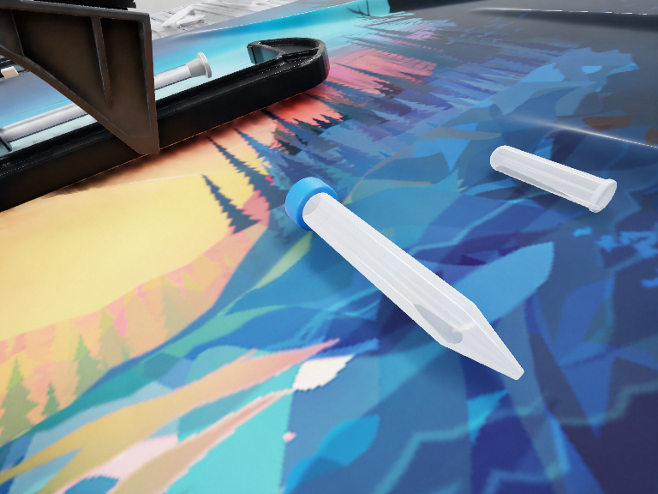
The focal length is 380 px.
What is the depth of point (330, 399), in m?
0.114
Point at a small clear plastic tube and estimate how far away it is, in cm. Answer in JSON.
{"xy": [509, 158], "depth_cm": 17.8}
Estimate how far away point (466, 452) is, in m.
0.098
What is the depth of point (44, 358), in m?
0.142
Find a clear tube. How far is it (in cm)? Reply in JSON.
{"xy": [455, 314], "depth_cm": 11.2}
